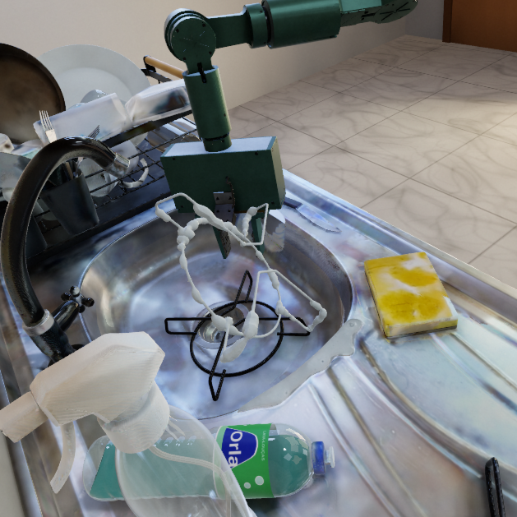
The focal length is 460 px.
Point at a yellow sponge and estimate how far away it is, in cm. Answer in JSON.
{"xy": [420, 304], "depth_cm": 51.7}
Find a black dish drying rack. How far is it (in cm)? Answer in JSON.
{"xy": [75, 219], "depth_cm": 69.0}
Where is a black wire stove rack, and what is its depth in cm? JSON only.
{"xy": [218, 374], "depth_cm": 61.1}
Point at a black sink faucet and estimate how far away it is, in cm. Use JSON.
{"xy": [13, 266], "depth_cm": 46.3}
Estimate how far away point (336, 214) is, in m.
0.707
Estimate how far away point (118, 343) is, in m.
0.218
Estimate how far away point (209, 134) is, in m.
0.574
